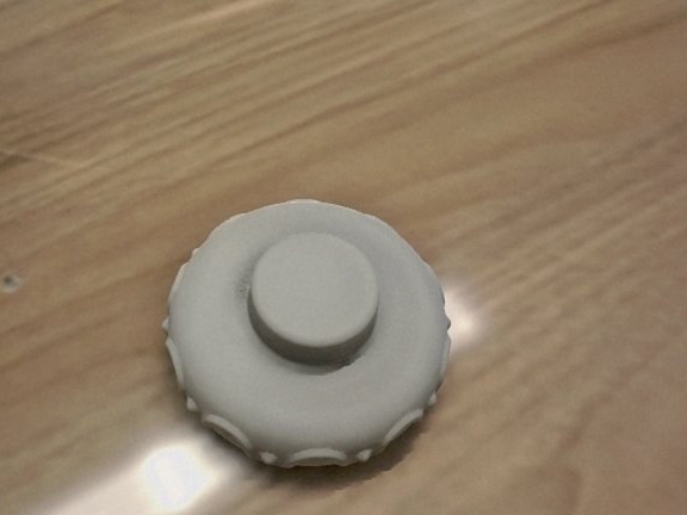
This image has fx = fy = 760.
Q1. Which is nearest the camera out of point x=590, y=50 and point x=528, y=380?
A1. point x=528, y=380

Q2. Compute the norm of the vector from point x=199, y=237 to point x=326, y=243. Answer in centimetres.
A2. roughly 4.2 centimetres

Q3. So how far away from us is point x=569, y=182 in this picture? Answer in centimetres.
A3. roughly 20.4 centimetres

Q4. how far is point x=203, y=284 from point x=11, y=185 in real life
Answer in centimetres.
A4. roughly 6.3 centimetres

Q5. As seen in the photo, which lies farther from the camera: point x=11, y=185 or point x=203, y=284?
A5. point x=11, y=185

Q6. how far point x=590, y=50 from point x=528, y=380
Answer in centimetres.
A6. roughly 11.1 centimetres

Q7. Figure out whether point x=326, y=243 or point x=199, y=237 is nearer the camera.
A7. point x=326, y=243

